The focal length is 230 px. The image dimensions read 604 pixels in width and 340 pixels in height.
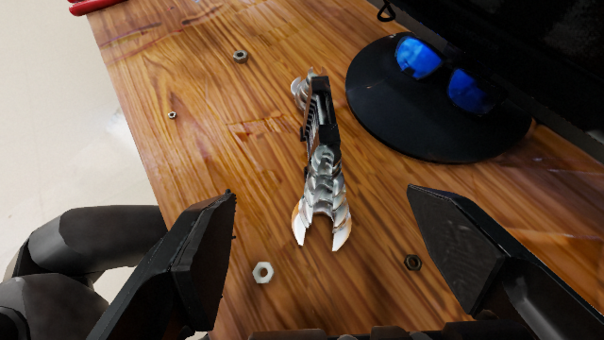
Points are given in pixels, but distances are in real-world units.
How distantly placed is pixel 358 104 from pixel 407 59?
83 millimetres

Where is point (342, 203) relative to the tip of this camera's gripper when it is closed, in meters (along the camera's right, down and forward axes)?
(0.024, 0.016, 0.073)

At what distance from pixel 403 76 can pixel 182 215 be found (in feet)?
0.924

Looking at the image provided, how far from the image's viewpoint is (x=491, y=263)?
0.061m

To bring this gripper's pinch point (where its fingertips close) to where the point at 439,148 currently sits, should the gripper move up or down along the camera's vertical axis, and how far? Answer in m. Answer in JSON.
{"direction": "up", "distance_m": 0.032}

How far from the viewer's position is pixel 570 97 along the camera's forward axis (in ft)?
0.559

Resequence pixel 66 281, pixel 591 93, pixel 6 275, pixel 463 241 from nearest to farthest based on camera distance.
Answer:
pixel 463 241, pixel 591 93, pixel 66 281, pixel 6 275

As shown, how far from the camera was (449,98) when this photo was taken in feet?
0.805

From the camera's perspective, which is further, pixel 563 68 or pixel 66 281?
pixel 66 281

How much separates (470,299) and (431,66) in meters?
0.257

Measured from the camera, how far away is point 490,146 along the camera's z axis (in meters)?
0.228

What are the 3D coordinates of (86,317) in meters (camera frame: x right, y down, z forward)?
(-0.228, 0.156, 0.241)

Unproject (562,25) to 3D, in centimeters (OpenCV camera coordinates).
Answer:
(17.9, -9.9, 15.7)

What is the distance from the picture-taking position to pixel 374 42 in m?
0.306

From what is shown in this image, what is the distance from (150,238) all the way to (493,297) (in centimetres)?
42.0

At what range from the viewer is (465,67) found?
23.4 cm

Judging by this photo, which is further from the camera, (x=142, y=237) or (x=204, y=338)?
(x=142, y=237)

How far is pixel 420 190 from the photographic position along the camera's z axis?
0.319 ft

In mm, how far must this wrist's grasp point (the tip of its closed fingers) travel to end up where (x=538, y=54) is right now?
206

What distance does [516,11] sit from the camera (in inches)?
6.79

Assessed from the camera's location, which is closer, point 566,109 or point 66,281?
point 566,109

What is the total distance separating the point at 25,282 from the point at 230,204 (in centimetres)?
28.2

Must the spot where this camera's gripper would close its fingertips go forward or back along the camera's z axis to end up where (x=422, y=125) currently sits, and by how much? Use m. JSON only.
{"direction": "forward", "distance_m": 0.129}

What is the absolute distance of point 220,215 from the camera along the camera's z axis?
84 millimetres

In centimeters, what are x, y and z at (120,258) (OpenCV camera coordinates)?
(-25.7, 12.5, 32.3)

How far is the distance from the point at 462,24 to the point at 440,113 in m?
0.081

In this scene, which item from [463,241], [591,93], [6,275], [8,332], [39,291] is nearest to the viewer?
[463,241]
